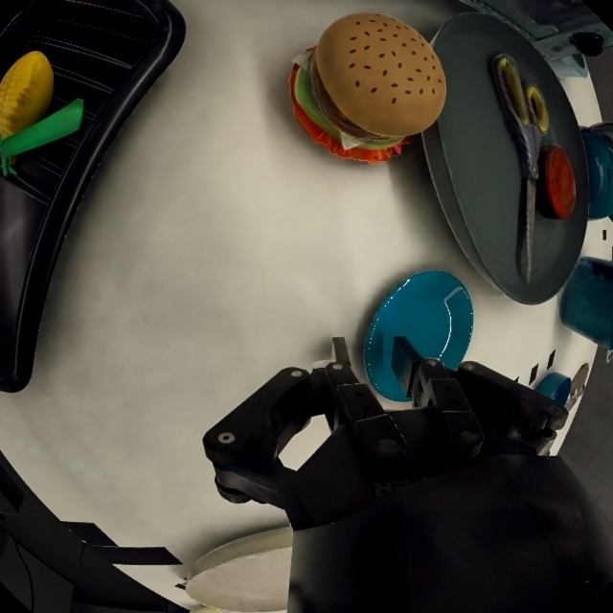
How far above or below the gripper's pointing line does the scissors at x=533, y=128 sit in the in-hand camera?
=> up by 182 mm
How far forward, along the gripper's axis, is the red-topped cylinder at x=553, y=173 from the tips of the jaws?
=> 45 mm
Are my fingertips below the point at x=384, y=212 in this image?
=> yes
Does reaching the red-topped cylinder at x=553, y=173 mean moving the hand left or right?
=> right
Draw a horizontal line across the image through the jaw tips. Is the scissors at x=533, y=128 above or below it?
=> above
